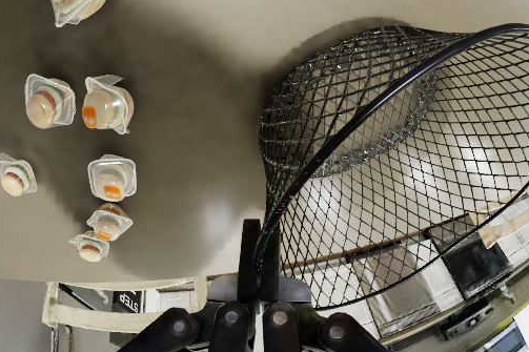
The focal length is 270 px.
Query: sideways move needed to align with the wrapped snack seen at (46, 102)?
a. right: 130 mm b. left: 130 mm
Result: b
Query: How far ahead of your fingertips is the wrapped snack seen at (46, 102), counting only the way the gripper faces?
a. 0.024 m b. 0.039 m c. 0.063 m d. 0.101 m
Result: b
